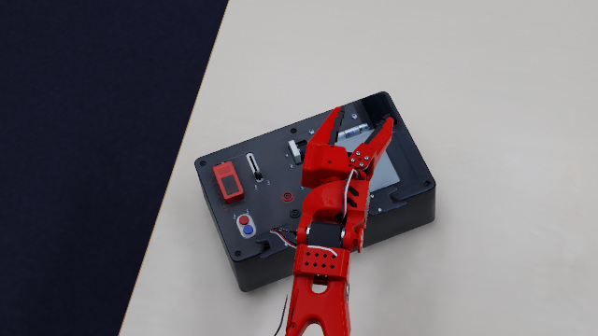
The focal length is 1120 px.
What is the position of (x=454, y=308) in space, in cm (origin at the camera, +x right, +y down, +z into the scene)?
(18.3, 16.5, 131.2)

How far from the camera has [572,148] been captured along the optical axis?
1412mm

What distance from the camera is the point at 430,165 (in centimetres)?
141.7

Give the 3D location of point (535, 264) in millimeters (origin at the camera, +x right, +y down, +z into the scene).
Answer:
(282, 115, 1332)

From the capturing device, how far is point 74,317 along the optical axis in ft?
7.08

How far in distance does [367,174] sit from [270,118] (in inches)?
13.52

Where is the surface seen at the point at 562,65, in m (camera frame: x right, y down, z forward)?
(0.349, -0.136, 1.481)

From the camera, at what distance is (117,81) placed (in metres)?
2.45

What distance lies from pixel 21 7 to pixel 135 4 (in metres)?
0.27

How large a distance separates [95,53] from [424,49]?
46.02 inches

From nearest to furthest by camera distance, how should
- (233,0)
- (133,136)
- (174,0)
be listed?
(233,0) → (133,136) → (174,0)

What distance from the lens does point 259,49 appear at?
1538 millimetres

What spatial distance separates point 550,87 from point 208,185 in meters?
0.47

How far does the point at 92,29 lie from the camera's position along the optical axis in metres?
2.54

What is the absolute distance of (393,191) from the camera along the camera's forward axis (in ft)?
4.21

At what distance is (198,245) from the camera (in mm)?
1385

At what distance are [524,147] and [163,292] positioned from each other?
1.606 ft

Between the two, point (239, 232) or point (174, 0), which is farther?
point (174, 0)

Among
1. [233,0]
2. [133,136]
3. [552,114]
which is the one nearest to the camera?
[552,114]

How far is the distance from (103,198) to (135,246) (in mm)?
138

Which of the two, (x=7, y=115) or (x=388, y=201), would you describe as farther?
(x=7, y=115)

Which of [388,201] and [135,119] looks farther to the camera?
[135,119]

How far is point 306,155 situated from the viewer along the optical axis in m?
1.13
